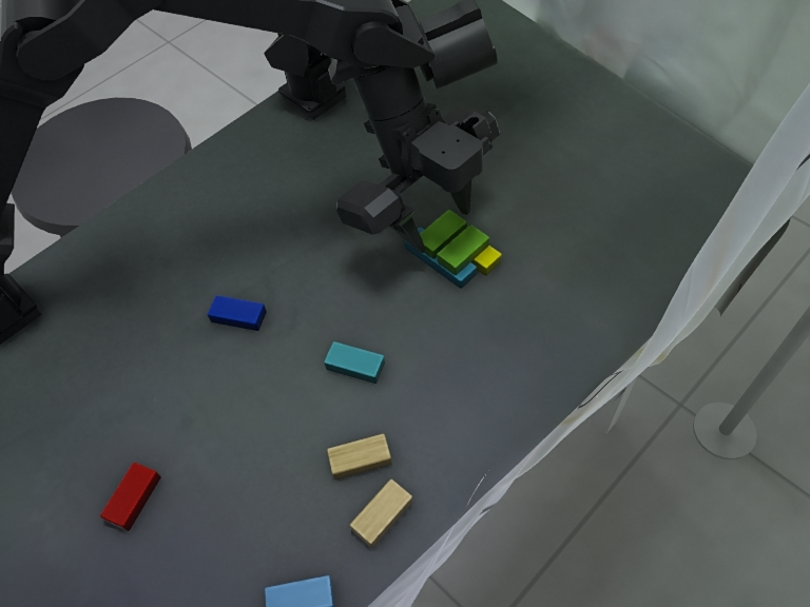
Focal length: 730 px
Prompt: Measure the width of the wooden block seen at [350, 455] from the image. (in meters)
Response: Looks like 0.029m.

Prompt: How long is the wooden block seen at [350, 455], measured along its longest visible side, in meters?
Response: 0.055m.

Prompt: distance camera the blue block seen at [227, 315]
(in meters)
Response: 0.770m or so.

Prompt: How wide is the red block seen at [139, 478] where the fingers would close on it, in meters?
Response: Close to 0.029m.

